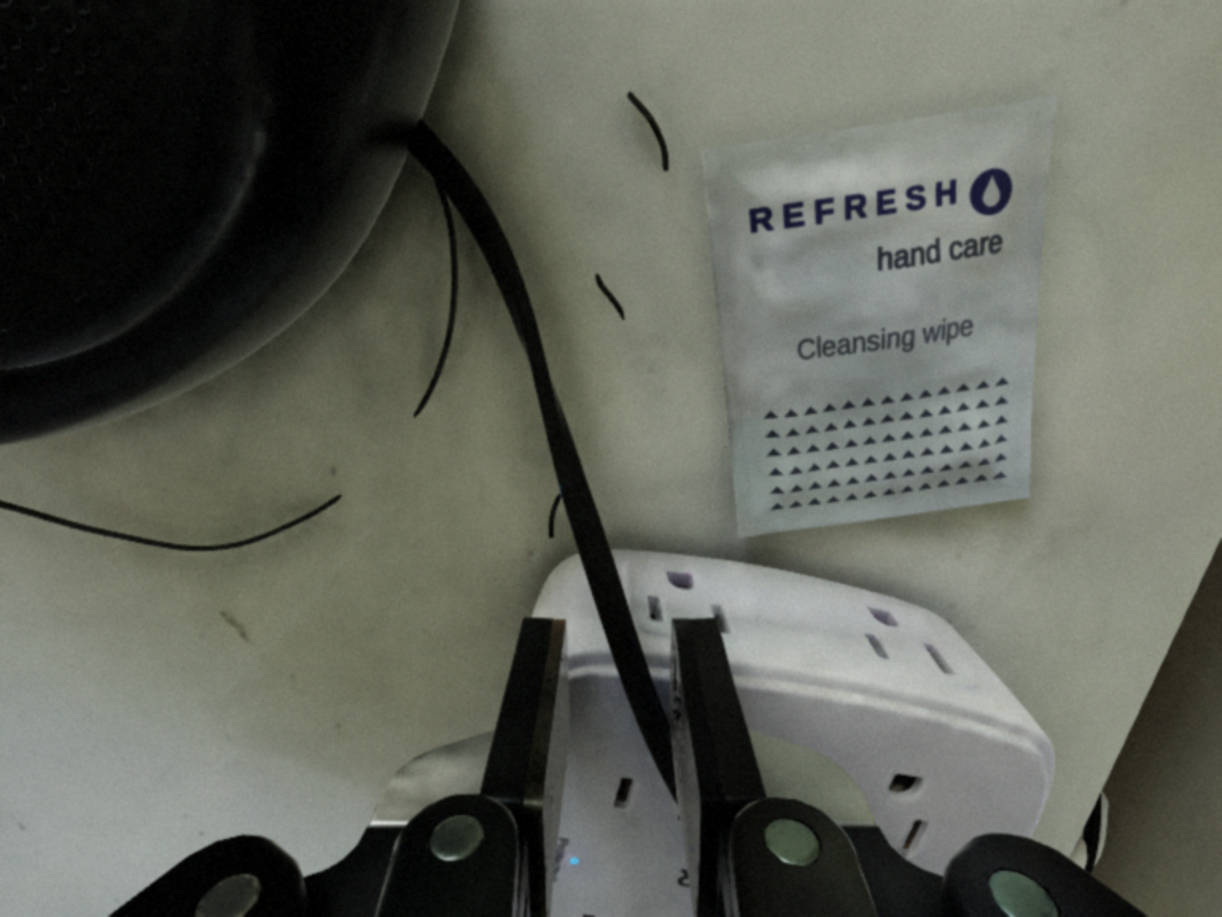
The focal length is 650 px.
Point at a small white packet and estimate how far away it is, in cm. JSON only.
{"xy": [895, 355], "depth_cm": 13.3}
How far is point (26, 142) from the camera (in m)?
0.077
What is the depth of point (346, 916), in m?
0.061
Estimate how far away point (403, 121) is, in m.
0.099
